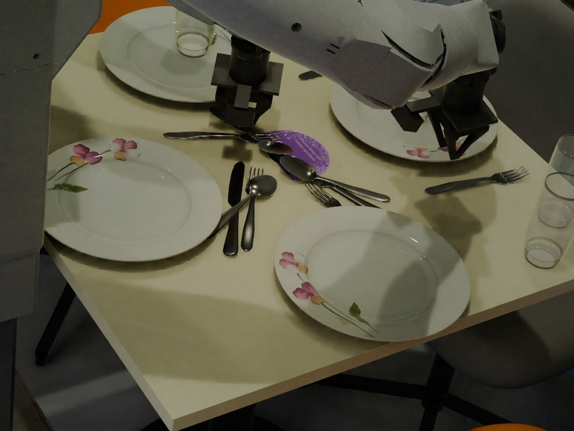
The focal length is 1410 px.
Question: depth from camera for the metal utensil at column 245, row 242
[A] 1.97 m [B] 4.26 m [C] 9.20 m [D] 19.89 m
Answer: A

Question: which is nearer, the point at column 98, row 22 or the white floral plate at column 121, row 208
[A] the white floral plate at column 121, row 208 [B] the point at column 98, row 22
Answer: A

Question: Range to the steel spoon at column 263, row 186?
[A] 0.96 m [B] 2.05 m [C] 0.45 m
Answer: B

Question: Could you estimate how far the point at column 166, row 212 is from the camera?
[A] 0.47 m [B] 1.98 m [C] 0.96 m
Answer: B

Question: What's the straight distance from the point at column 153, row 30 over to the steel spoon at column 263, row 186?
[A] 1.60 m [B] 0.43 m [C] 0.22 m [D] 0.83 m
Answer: B

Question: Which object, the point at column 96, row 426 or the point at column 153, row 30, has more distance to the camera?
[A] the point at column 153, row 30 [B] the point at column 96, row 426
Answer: B

